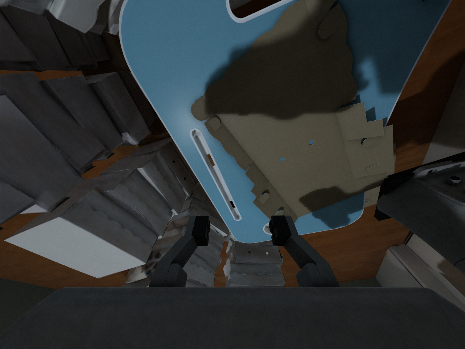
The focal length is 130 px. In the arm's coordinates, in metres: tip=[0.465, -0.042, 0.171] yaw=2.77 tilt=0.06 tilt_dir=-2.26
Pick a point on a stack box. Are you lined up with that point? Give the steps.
Stack box: at (110, 93)
Spot straight below the gripper: (234, 140)
Offset right in the picture ≈ -0.255 m
Offset up in the picture ≈ 0.062 m
Picture right, in the arm's axes = (cos(yaw), sin(yaw)) = (cos(2.77), sin(2.77)) = (-0.932, 0.363)
Picture up, in the arm's axes = (-sin(yaw), cos(yaw)) = (-0.363, -0.932)
Move = offset right · picture right + offset up · picture up = -0.255 · (-0.932, 0.363) + 0.062 · (-0.363, -0.932) = (0.215, -0.150) m
New position = tip + move = (0.465, -0.042) + (0.215, -0.150) = (0.680, -0.192) m
Length of the move = √(0.215² + (-0.150)²) = 0.262 m
Lined up (within 0.02 m)? 0.262 ≥ 0.02, so no
